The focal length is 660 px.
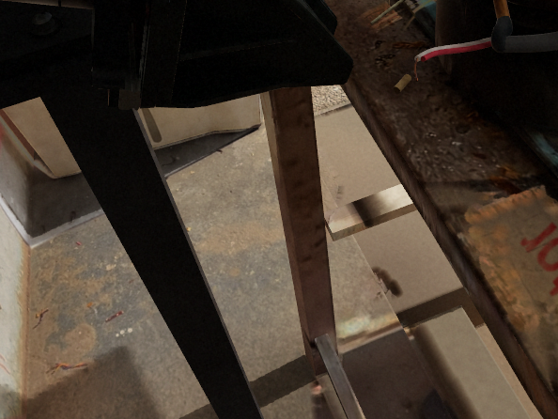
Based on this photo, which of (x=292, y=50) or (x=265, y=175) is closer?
(x=292, y=50)

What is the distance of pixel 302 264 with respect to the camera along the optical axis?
0.863 meters

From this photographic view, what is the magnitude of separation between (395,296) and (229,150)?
1.672ft

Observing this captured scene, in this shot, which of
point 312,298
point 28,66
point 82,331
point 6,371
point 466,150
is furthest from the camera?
point 82,331

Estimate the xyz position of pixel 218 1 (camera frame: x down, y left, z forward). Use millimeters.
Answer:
(-71, 21, 227)

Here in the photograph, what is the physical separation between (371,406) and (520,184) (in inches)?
35.12

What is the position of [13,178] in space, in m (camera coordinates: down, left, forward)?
(-0.064, 0.548, 1.388)

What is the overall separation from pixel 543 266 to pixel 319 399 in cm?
91.8

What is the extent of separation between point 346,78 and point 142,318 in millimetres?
1053

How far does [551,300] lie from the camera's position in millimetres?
235

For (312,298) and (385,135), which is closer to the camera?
(385,135)

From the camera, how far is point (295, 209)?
77.2 centimetres

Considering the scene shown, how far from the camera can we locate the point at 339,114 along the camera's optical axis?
1.524 metres

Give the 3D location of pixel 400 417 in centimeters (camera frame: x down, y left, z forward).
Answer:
(33.5, -19.6, 107.6)

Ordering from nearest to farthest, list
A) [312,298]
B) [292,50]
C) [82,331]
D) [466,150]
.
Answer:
[292,50] → [466,150] → [312,298] → [82,331]

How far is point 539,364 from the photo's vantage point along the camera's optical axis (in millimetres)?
222

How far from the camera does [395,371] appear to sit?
1.123 m

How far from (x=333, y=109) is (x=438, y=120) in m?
1.258

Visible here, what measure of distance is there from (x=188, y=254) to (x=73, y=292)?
0.771 meters

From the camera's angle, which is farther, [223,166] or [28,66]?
[223,166]

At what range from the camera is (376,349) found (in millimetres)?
1152

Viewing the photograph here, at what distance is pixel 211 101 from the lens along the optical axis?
0.807ft

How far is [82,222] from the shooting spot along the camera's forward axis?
141.5 cm
